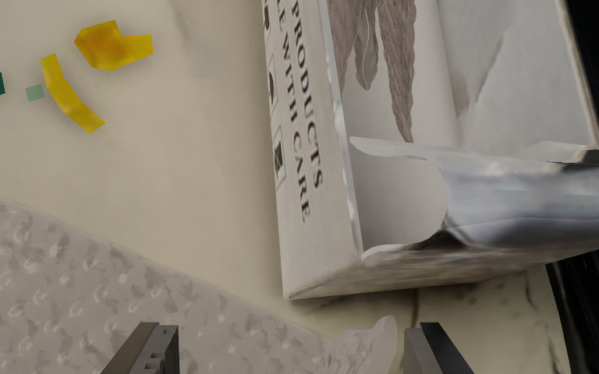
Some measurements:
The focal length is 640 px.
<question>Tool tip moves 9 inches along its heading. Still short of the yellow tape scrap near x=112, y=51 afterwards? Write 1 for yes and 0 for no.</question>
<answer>0</answer>
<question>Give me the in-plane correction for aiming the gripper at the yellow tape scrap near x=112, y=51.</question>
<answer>3.0 inches left, 2.4 inches up</answer>
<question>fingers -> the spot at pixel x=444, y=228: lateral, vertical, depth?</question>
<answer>1.3 inches right, 0.8 inches up, 0.7 inches forward</answer>
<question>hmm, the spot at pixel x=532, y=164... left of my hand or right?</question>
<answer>Right</answer>
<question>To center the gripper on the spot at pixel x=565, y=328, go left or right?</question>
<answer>Right</answer>
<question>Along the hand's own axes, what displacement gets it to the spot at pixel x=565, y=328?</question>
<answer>5.0 inches right, 2.6 inches down, 6.9 inches forward</answer>
